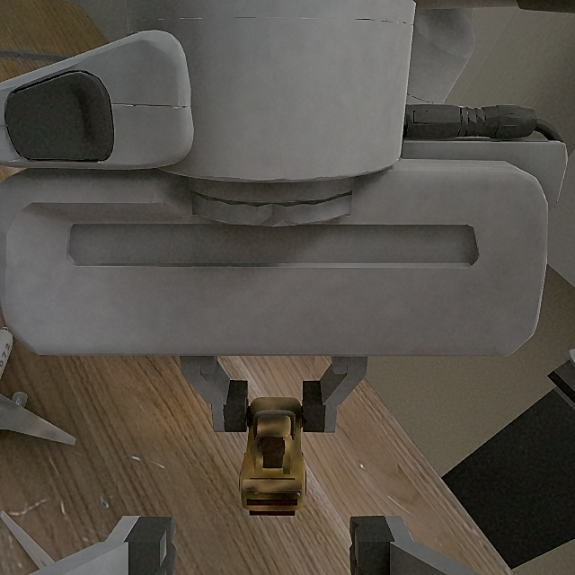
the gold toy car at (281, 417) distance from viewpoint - 20.4 cm.
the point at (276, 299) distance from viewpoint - 17.7 cm.
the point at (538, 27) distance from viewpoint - 165.3 cm.
